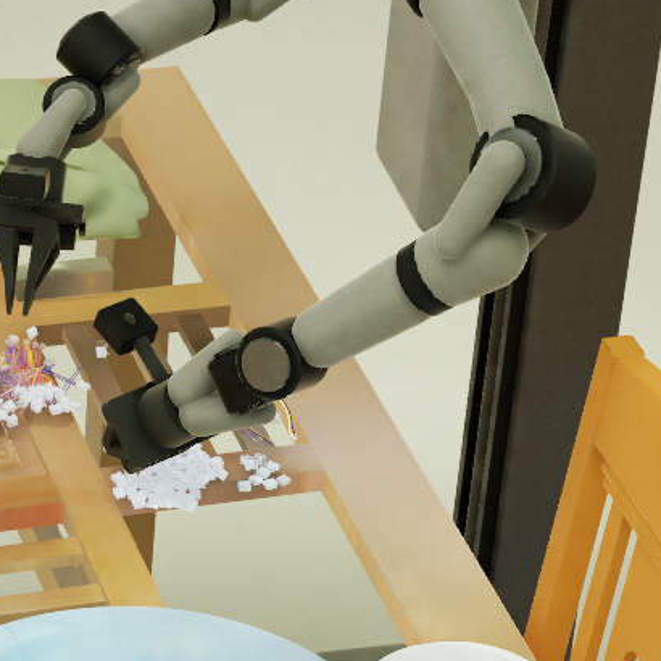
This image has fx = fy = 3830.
From where the camera stands, is the spot at pixel <602, 284> or the spot at pixel <553, 153> closer?
The spot at pixel <553, 153>

How far away from the viewer does the spot at pixel <39, 224> sit (feet)?
Roughly 11.5 feet

Tell me the distance from the viewpoint to the spot at pixel <91, 44>. Measure in feet.
Roughly 11.6 feet

What distance separates the spot at pixel <508, 581> from the camera (feet)?
Roughly 12.6 feet

need distance the spot at pixel <553, 153> to the spot at pixel <39, 224>
Measure in feet.
Roughly 2.0 feet

Estimate depth: the spot at pixel <33, 239>. Measure in feet.
Roughly 11.5 feet

i need the depth for the spot at pixel <208, 7>
Measure in feet.
Roughly 12.0 feet

